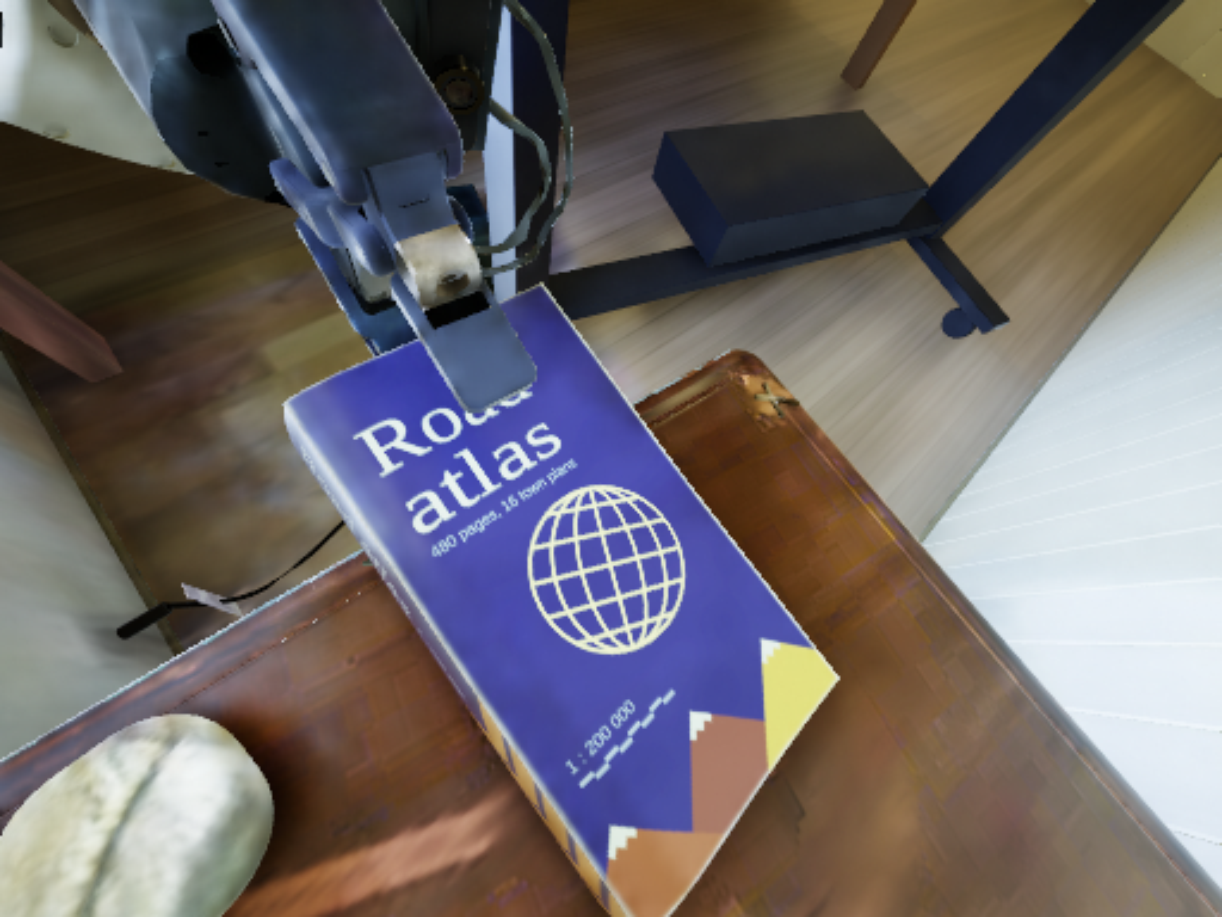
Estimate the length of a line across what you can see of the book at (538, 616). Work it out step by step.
Real size ≈ 10.6 cm
Edges: (447, 678), (704, 504)
Size in pixels = √((704 - 447)² + (678 - 504)²) = 310 px
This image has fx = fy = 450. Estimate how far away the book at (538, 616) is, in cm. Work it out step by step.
Distance = focal length · real size / size in pixels = 450 · 10.6 / 310 = 15.4 cm
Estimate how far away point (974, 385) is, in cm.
104.1
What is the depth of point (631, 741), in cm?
13.8
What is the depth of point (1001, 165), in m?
0.887
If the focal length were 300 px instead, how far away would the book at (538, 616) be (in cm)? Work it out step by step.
Distance = focal length · real size / size in pixels = 300 · 10.6 / 310 = 10.3 cm
